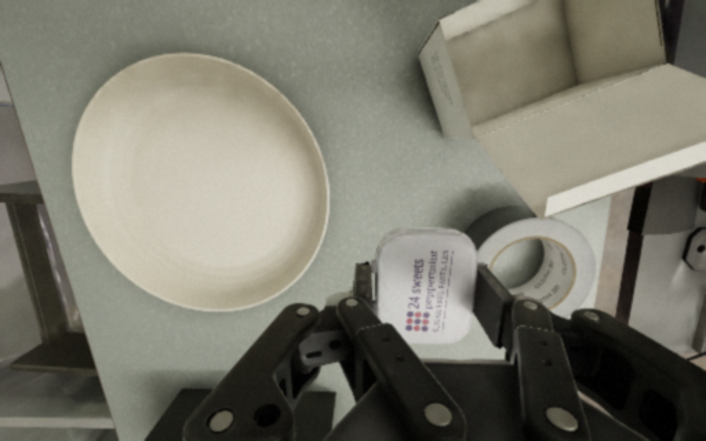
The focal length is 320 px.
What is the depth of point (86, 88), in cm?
31.7
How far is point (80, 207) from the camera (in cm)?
31.1
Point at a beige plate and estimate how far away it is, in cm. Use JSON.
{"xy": [152, 181], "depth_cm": 33.1}
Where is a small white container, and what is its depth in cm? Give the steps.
Location: (414, 302)
Edge pixels: (424, 227), (424, 343)
Apparent size = 343 - 227 = 116 px
Real size ≈ 6.0 cm
Distance from the camera = focal length × real size / apparent size = 320 × 6.0 / 116 = 16.6 cm
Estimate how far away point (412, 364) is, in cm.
8.2
